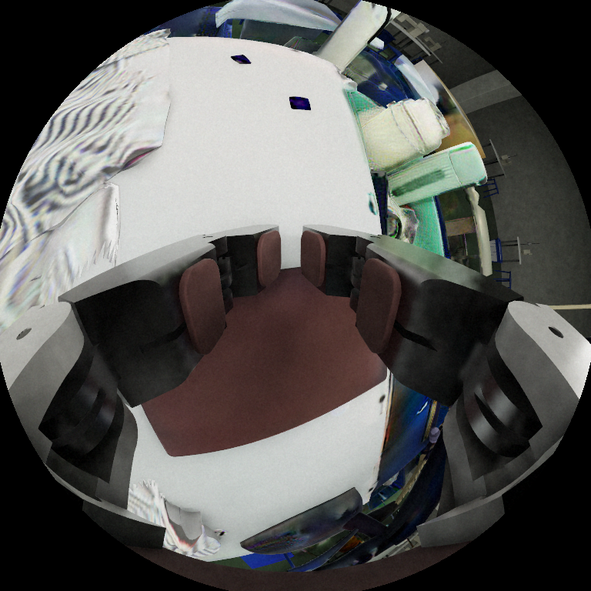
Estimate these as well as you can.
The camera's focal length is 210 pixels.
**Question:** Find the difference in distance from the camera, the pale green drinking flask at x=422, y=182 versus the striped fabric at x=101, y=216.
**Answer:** Along the optical axis, the pale green drinking flask at x=422, y=182 is offset behind the striped fabric at x=101, y=216 by 19.6 centimetres.

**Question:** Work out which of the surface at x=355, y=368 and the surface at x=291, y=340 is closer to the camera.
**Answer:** For the surface at x=355, y=368 versus the surface at x=291, y=340, closer to the camera is the surface at x=291, y=340.

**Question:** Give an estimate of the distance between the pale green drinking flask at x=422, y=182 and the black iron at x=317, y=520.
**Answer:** From the pale green drinking flask at x=422, y=182 to the black iron at x=317, y=520 it is 57.7 centimetres.

